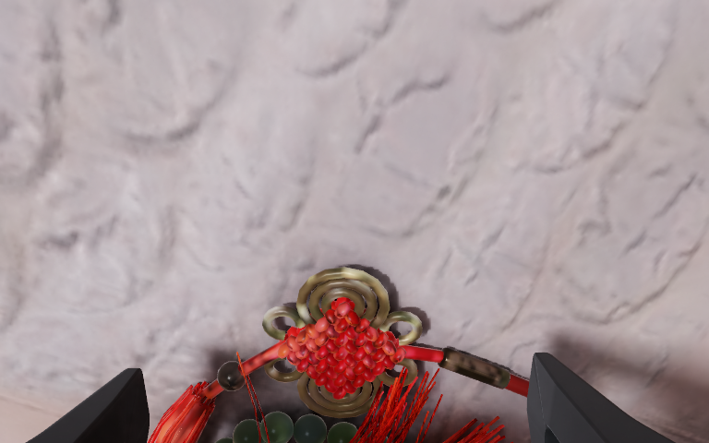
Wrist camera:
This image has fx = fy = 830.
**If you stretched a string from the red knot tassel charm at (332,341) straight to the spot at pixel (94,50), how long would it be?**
7.6 cm

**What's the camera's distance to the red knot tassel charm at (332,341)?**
17.8 cm

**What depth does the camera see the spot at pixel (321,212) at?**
16.9 cm

